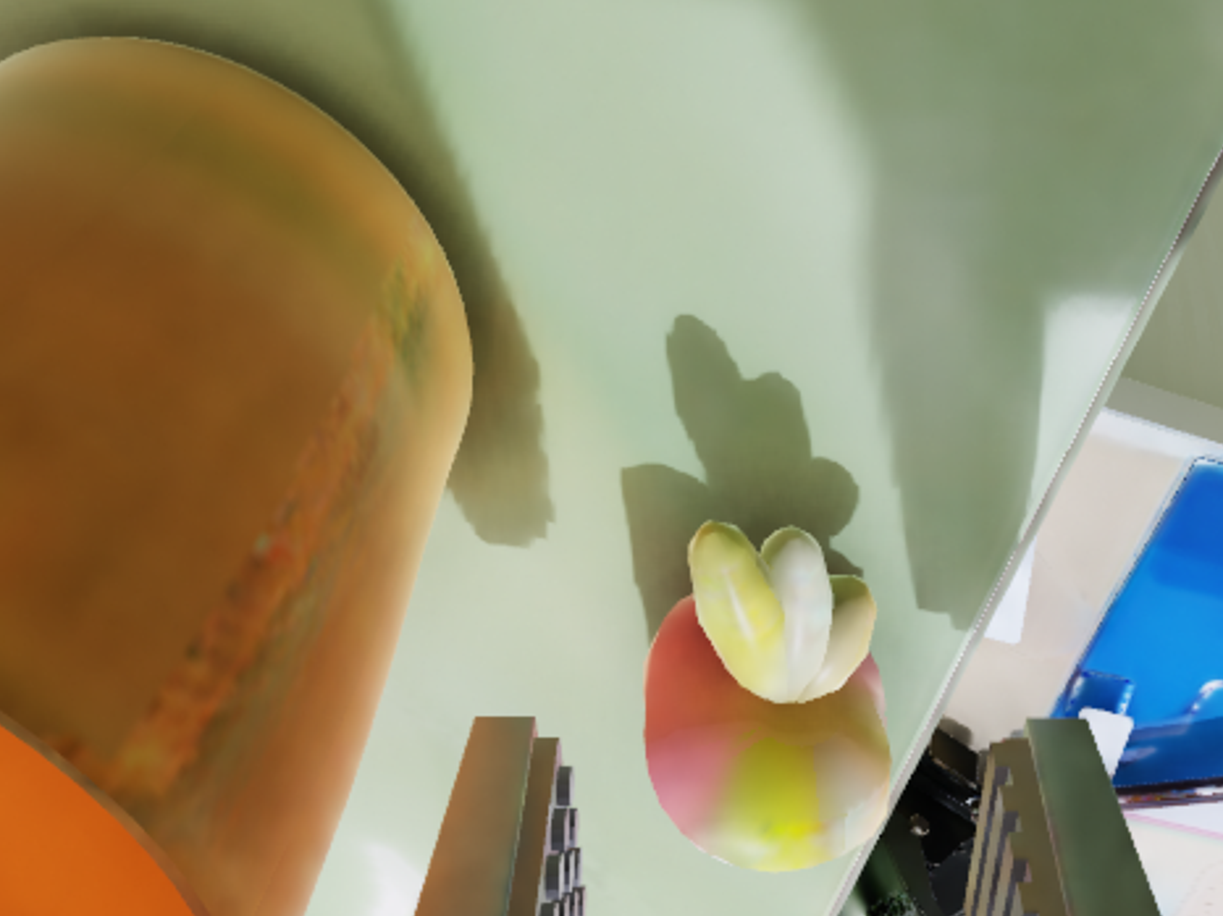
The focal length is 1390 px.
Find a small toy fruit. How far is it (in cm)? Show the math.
Location: (757, 754)
Edges: (767, 538), (767, 870)
Size in the image = 870 - 538 = 332 px
Actual size: about 2.9 cm
Depth = focal length * actual size / size in the image = 1390 * 2.9 / 332 = 12.1 cm
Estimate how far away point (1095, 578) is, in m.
0.42
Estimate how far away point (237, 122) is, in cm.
9.8
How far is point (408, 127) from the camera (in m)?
0.11
